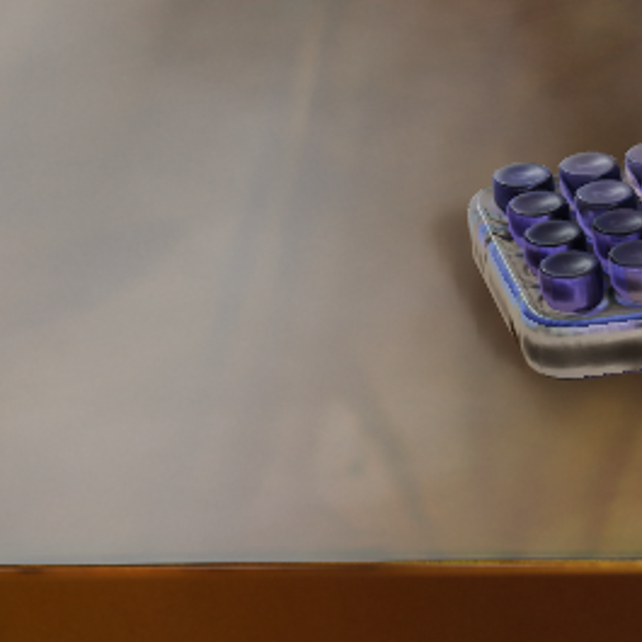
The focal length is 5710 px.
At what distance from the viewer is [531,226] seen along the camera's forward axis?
5.364 feet

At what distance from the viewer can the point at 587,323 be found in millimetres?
1603

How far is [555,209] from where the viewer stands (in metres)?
1.643

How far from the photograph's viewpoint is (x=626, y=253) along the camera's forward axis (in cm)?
161.7

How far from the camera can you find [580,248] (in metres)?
1.627
